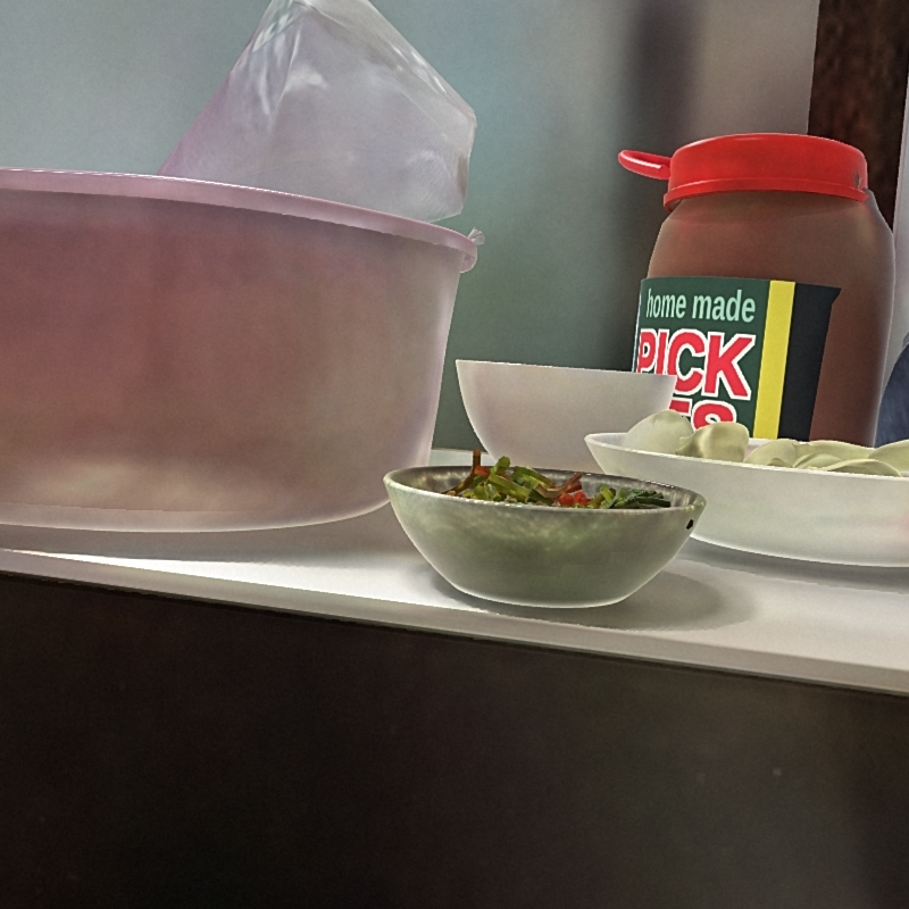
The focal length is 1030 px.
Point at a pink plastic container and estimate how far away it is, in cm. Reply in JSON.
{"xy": [116, 415], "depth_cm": 30.8}
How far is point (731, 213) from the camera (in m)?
0.611
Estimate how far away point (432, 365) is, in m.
0.391
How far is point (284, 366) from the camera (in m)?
0.324
